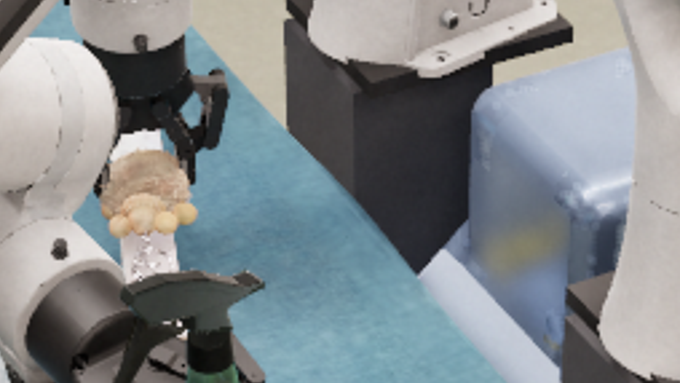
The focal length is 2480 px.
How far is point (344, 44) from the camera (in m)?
2.168
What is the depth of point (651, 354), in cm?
183.4
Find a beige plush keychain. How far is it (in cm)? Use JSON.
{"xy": [151, 188], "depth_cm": 189.8}
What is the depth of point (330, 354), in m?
1.880
